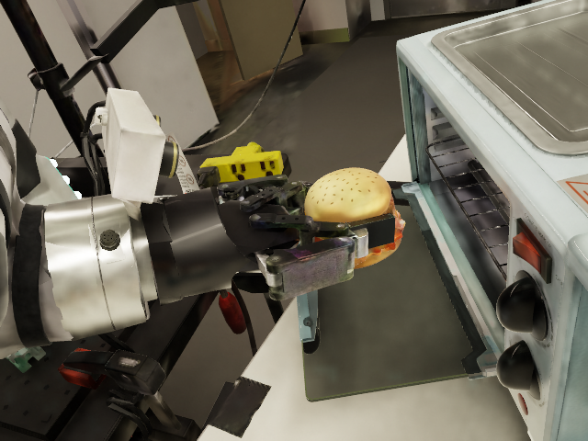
- estimated depth of the surface at (x=322, y=428): 36.8 centimeters
- the surface at (x=155, y=0) camera depth: 70.5 centimeters
- the surface at (x=234, y=256) / the surface at (x=351, y=143) distance: 207.8 centimeters
- viewer distance to the surface at (x=351, y=143): 231.3 centimeters
- the surface at (x=107, y=53) depth value: 65.6 centimeters
- camera range to the surface at (x=332, y=199): 33.6 centimeters
- the surface at (x=234, y=256) distance to camera: 30.0 centimeters
